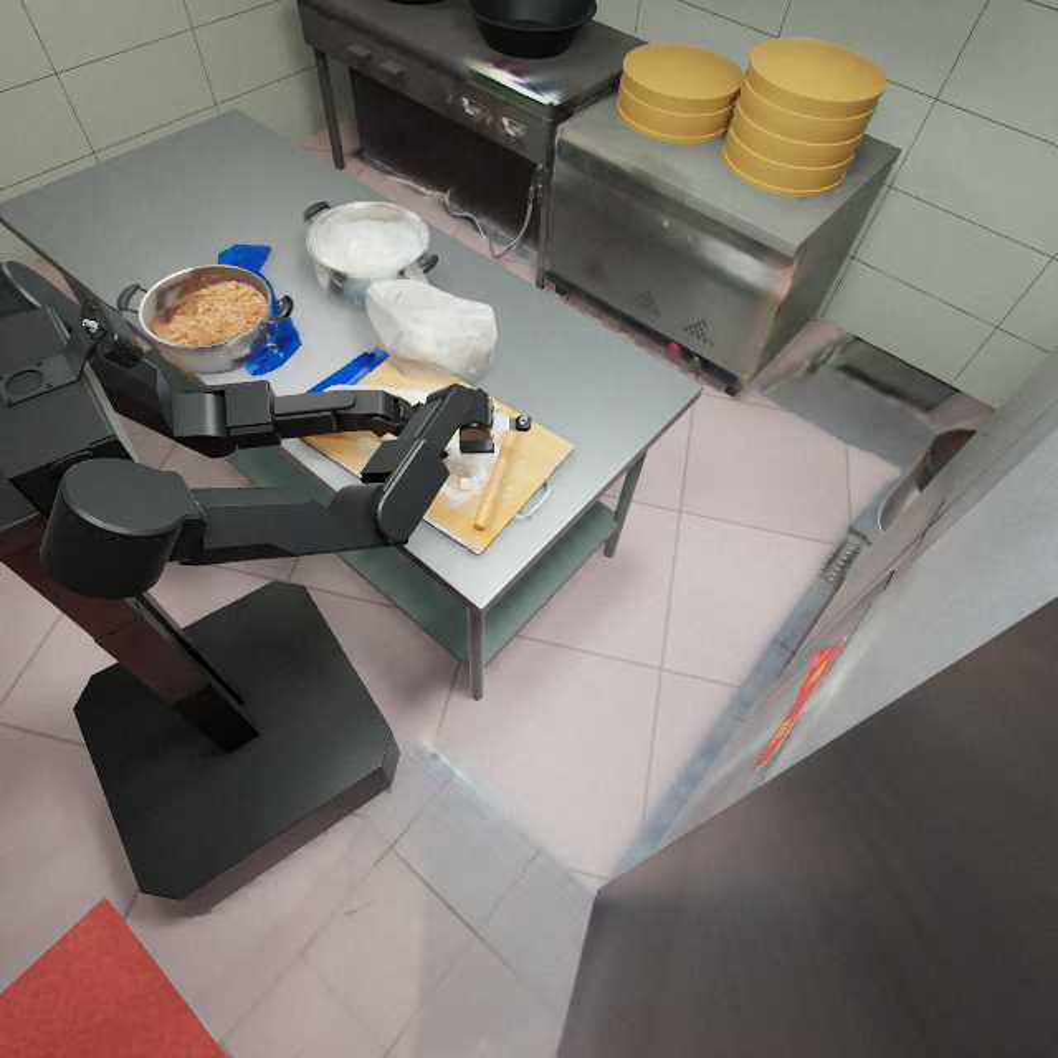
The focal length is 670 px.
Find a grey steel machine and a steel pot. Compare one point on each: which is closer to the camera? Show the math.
Grey steel machine: at (629, 248), depth ≈ 250.0 cm
Steel pot: at (157, 295), depth ≈ 155.9 cm
Depths: 155.9 < 250.0
Closer: steel pot
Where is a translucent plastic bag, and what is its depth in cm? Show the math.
Location: (455, 331)
Opposite edges: (367, 292), (489, 366)
Size in the image = sqrt((489 - 367)^2 + (366 - 292)^2) = 143 px
True size ≈ 30.5 cm
Depth = focal length * true size / size in the image = 670 * 30.5 / 143 = 142.9 cm
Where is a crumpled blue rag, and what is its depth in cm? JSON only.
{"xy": [285, 344], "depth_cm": 157.5}
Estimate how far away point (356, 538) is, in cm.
95.6
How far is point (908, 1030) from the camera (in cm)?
35.5
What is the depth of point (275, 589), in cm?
183.3
